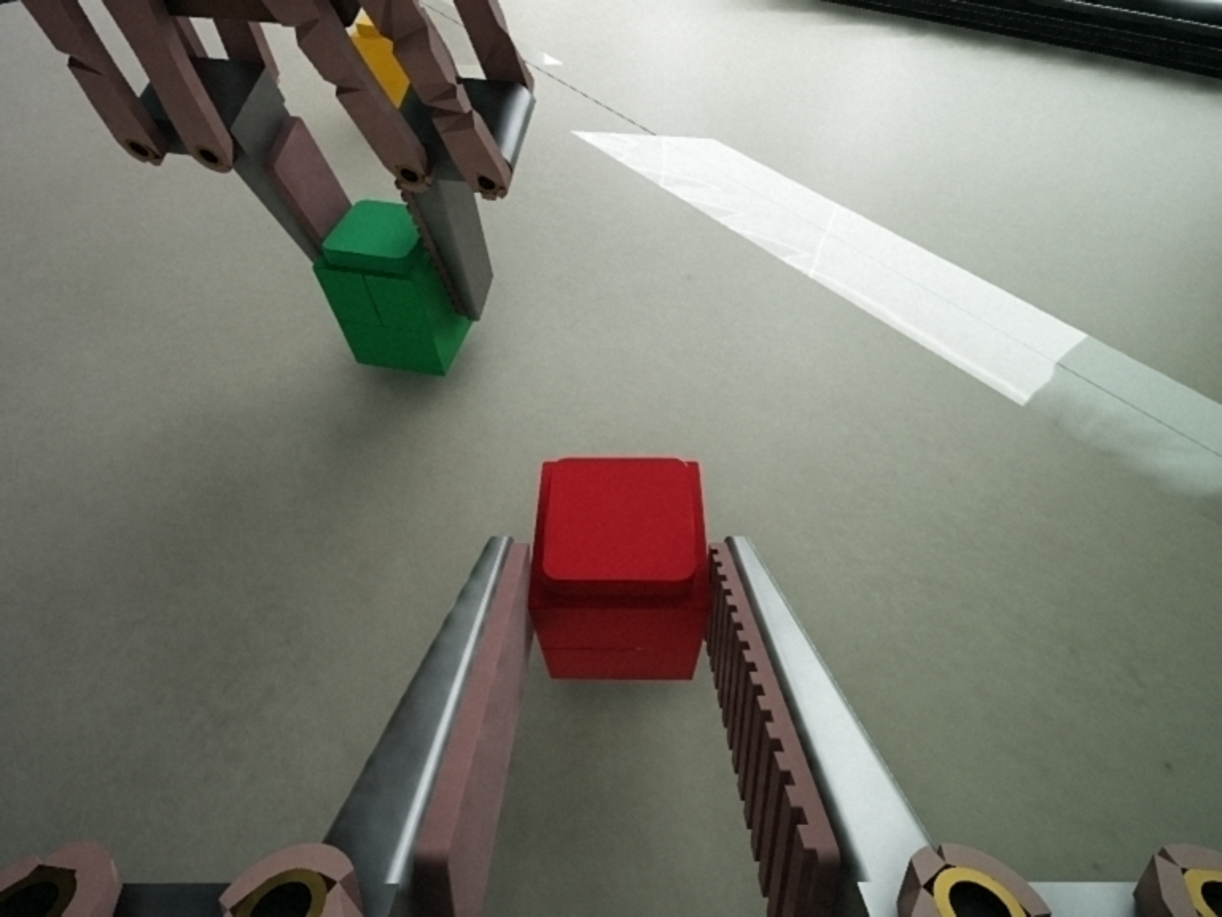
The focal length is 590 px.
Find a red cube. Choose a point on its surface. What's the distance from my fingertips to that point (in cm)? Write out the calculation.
Where the fingertips would meet: pixel (619, 590), depth ≈ 10.7 cm
Red cube: pixel (605, 538), depth ≈ 10.4 cm
Forward = object depth - fingertip depth = 10.4 - 10.7 = -0.3 cm
Right of the fingertips ≈ -0.2 cm
Down from the fingertips ≈ -1.0 cm
Straight-line distance = √(forward² + right² + down²) = √((-0.3)² + (-0.2)² + (-1.0)²) = 1.1 cm
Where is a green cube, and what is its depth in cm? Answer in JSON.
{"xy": [424, 328], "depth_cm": 18.1}
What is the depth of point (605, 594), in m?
0.10
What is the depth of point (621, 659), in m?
0.12
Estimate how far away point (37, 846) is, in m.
0.13
